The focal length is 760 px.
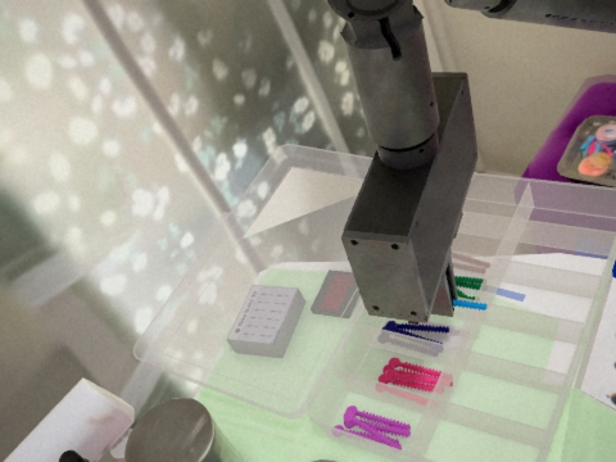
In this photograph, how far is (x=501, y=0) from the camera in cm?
46.8

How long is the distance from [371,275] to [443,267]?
0.231 ft

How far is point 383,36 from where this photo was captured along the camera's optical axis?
1.418ft

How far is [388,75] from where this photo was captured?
0.438 m

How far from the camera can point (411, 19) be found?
1.419 feet

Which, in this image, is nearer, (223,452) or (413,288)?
(413,288)

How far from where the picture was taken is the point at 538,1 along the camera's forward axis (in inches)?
18.42

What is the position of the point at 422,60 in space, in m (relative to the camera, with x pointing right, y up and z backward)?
(0.067, 0.099, -0.443)

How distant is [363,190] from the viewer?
49.2cm

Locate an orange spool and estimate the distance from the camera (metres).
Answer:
(601,166), 1.566 metres

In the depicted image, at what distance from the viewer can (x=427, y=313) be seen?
20.01 inches

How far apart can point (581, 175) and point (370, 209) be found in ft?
3.999

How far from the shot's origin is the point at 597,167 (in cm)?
156.8

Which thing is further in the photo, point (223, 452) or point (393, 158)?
point (223, 452)

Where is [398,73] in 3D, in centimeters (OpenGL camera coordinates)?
(5.2, 9.0, -43.7)

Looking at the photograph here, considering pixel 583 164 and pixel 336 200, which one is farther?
pixel 583 164

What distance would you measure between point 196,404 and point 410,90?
1.082 feet

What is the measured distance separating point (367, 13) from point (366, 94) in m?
0.052
